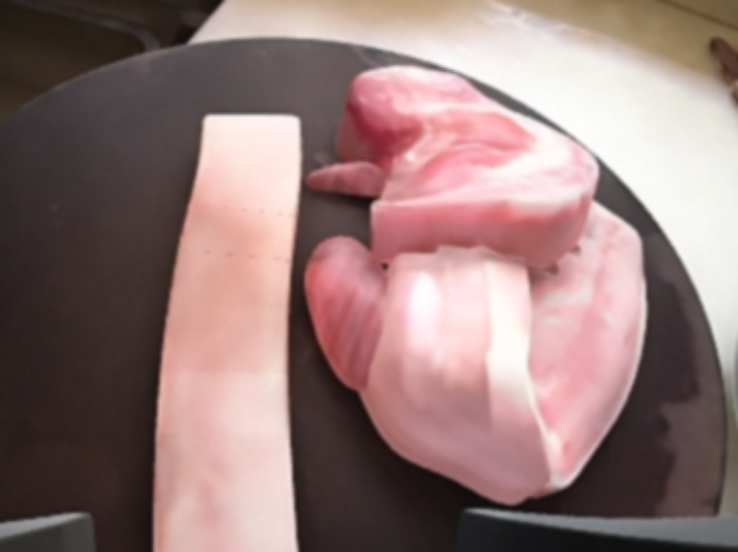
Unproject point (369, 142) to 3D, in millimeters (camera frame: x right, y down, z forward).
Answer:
(0, -53, 280)

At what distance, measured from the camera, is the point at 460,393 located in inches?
7.88

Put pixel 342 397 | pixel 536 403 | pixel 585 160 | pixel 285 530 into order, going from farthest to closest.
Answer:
pixel 585 160 → pixel 342 397 → pixel 536 403 → pixel 285 530

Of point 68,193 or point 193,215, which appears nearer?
point 193,215

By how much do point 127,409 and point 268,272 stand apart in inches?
2.54

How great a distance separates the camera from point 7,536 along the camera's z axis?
0.061 m

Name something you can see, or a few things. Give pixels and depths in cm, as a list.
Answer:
- pink raw meat (446, 131): 26.7 cm

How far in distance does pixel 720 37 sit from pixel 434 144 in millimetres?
319

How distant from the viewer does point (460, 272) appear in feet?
0.726

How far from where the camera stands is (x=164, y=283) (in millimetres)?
246

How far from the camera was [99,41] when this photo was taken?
0.485 m

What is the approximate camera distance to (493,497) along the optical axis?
0.703 feet

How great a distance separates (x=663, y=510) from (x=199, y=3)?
16.73 inches

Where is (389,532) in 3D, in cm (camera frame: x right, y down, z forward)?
(0.8, 7.8, 20.7)

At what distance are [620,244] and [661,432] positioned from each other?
72mm

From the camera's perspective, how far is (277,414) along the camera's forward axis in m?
0.204

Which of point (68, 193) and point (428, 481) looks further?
point (68, 193)

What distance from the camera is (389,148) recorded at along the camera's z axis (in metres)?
0.274
